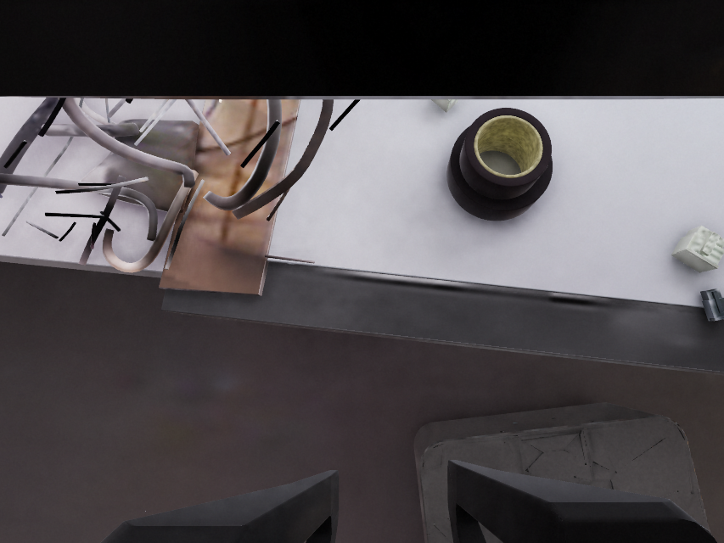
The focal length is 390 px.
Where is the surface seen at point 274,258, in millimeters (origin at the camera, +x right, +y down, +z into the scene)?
(-52, -8, 240)

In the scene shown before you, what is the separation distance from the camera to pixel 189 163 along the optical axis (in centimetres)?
25.5

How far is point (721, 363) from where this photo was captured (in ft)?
0.705

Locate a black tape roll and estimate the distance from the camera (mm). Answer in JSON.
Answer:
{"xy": [531, 139], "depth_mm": 215}

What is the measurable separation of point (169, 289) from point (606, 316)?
27.0cm

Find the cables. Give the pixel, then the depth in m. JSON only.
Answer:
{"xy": [32, 126], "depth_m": 0.264}

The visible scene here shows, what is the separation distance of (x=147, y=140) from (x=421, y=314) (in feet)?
0.685

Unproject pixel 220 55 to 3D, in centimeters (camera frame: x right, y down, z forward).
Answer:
(-0.6, -0.9, 1.7)

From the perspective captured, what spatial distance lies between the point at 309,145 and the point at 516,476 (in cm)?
12.5

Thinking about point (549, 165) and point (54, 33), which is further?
point (549, 165)

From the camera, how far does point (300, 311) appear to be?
242mm

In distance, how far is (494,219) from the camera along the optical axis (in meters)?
0.236

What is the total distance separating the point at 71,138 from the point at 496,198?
273 mm

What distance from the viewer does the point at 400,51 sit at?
1.6 centimetres

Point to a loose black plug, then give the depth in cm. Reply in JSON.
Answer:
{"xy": [710, 300], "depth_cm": 21.4}

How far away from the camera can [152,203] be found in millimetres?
245

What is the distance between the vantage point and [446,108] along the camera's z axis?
25.2 centimetres

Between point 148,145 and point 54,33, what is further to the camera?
point 148,145

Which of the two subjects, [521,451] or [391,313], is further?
[521,451]

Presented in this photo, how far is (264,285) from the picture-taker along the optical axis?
24.7cm
